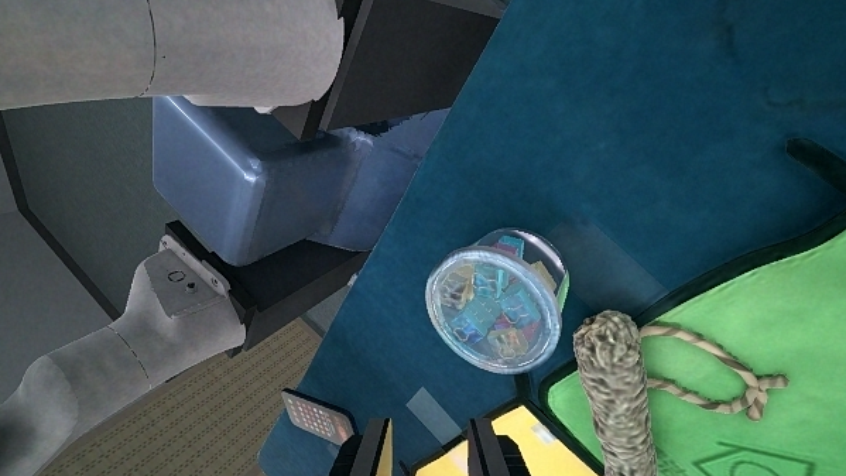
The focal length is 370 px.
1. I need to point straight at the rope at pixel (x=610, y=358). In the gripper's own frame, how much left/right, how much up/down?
0.127 meters right, then 0.022 meters down
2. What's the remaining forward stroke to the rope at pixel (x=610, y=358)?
0.145 meters
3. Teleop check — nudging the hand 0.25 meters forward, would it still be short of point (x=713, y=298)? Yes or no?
no
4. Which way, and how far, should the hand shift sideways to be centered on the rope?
0.127 meters right
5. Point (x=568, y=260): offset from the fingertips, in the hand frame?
0.111 meters right, then 0.043 meters up, then 0.188 meters forward
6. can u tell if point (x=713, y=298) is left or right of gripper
right
